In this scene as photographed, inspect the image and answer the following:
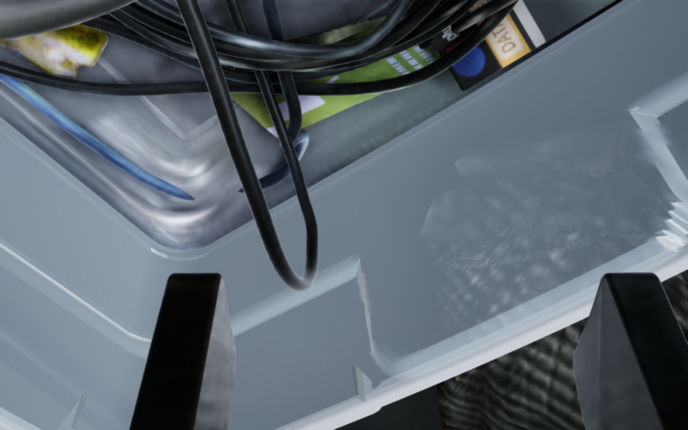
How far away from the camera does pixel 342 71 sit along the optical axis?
0.324 meters

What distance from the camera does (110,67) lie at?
33.8cm

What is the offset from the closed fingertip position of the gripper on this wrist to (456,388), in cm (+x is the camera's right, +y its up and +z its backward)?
(5.3, -8.3, -29.2)

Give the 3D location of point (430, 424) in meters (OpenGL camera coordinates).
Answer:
(0.064, -0.155, -0.536)

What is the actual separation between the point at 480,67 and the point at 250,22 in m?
0.104

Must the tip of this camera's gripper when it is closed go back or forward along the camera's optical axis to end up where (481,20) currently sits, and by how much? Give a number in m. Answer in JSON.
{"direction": "forward", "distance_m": 0.189}

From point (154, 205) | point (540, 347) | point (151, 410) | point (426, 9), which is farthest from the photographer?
point (154, 205)

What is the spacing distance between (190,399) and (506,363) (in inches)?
11.49

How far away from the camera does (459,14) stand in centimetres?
29.3

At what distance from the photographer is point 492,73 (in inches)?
12.40

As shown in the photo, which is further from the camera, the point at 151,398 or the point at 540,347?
the point at 540,347

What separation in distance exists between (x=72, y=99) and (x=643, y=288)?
30.8 centimetres

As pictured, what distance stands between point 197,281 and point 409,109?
25.9cm

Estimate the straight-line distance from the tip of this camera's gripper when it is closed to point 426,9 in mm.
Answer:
197

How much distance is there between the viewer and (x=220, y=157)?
1.212ft

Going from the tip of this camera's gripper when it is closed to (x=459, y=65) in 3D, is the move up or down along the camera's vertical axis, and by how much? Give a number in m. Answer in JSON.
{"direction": "up", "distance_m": 0.077}

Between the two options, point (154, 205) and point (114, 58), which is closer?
point (114, 58)

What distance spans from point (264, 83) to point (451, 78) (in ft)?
0.283

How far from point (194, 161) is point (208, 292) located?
28.4cm

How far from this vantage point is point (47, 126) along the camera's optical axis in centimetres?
34.8

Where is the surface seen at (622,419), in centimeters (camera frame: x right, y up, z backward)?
(3.5, -2.6, -9.1)

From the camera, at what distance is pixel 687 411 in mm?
82

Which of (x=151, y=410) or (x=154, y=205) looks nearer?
(x=151, y=410)

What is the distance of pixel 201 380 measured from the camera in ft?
0.281

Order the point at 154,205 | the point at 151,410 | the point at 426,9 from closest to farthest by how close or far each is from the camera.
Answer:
the point at 151,410
the point at 426,9
the point at 154,205

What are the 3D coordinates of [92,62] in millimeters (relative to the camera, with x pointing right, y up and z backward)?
(-115, 70, -332)

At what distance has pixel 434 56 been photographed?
326 millimetres
